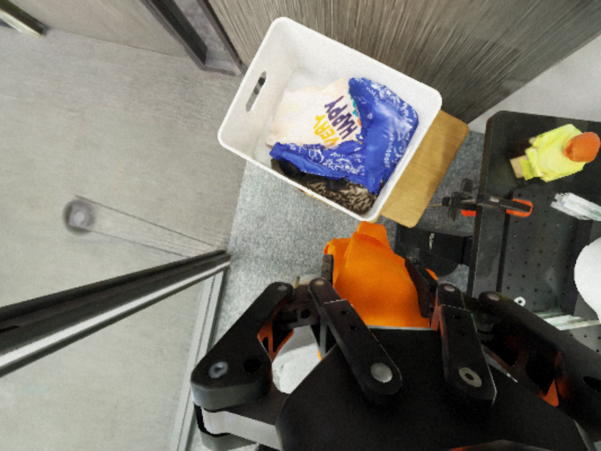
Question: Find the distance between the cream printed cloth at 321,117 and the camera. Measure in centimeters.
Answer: The cream printed cloth at 321,117 has a depth from the camera of 51.2 cm.

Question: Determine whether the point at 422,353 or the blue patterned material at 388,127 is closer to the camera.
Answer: Depth-wise, of the point at 422,353 and the blue patterned material at 388,127, the nearer is the point at 422,353.

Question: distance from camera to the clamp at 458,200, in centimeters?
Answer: The depth of the clamp at 458,200 is 46.6 cm.

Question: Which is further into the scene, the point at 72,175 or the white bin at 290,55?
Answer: For the point at 72,175 versus the white bin at 290,55, the deeper object is the point at 72,175.

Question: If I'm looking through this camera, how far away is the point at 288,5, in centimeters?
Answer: The distance from the camera to the point at 288,5 is 61.5 cm.

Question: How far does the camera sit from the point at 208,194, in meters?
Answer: In camera coordinates, the point at 208,194 has a depth of 1.397 m.

